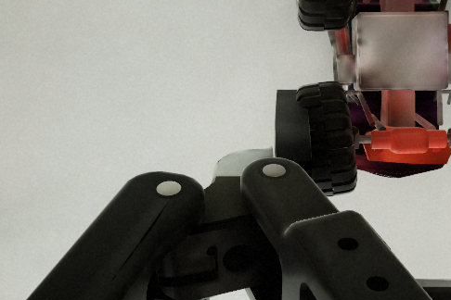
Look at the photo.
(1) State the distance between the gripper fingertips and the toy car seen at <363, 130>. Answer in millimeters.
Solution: 19
